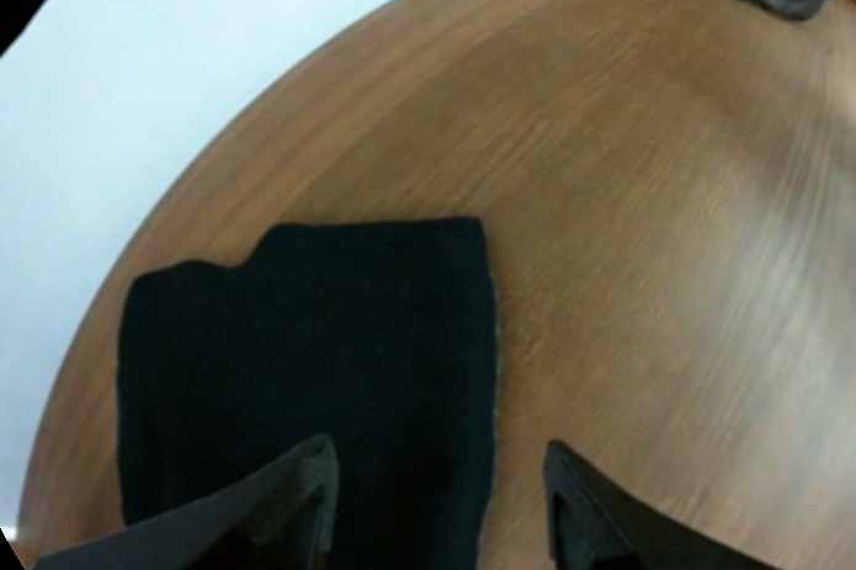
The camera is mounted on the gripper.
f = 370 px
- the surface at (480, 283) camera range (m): 0.153
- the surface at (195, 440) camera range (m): 0.139
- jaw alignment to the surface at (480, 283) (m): 0.014 right / 0.022 up
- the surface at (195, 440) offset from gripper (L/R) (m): 0.134 left
